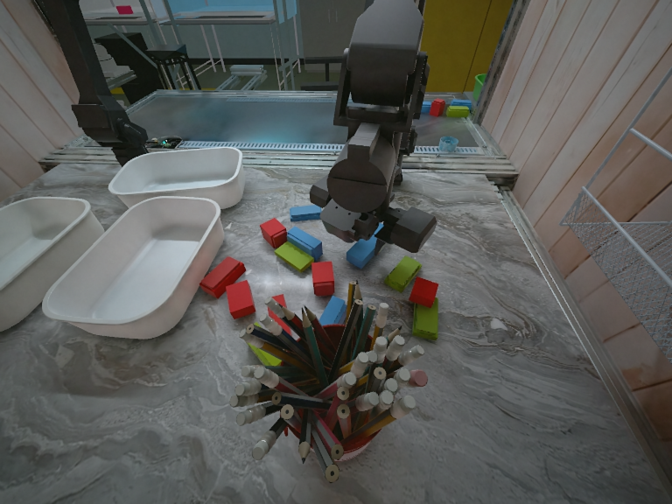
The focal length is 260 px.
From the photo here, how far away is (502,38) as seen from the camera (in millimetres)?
671

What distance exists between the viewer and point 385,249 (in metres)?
0.47

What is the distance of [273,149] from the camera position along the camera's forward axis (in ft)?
2.39

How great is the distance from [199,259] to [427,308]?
1.128 ft

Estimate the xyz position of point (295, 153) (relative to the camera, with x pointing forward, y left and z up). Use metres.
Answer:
(0.718, 0.112, 0.270)

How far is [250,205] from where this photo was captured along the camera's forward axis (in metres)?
0.56

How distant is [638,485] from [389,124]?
1.388 ft

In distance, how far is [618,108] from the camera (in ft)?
1.31

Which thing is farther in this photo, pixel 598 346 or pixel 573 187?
pixel 573 187

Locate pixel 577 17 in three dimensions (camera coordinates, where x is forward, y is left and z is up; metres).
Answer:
(0.481, -0.445, 0.432)

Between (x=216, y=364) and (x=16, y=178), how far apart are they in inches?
31.82

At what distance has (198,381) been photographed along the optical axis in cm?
32.2

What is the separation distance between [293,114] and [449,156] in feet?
1.77

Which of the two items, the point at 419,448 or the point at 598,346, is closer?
the point at 419,448

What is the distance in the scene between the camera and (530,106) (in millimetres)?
600

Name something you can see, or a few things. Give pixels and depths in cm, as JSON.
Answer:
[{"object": "white container", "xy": [122, 279], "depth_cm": 42.4}, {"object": "wire basket shelf", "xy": [661, 84], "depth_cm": 20.6}, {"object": "green toy brick", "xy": [402, 280], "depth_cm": 40.3}, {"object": "blue rectangular block", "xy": [314, 211], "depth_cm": 51.9}, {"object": "pencil", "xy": [319, 365], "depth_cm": 22.4}]

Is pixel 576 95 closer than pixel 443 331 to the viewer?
No

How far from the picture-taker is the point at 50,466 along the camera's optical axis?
269 mm
